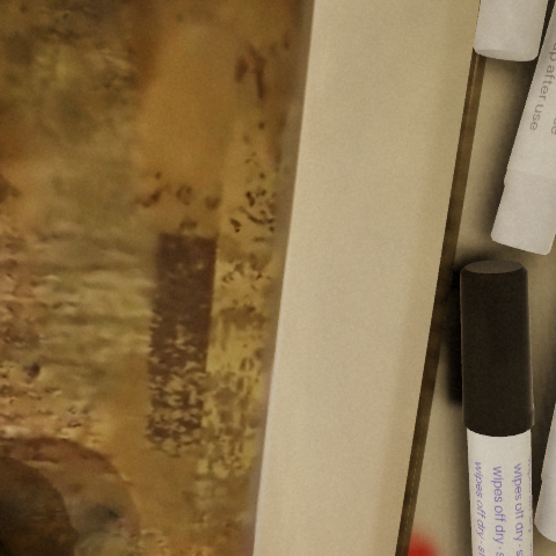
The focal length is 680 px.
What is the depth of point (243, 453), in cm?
103.9
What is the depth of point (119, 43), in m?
0.875
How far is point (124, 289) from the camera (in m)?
0.943
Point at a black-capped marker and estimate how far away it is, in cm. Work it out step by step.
Pixel: (502, 498)
Opposite edges: (470, 492), (531, 491)
Size in the image = sqrt((531 - 470)**2 + (492 - 491)**2) = 61 px
Real size ~ 1.5 cm
Depth = focal length * real size / size in the image = 680 * 1.5 / 61 = 16.7 cm
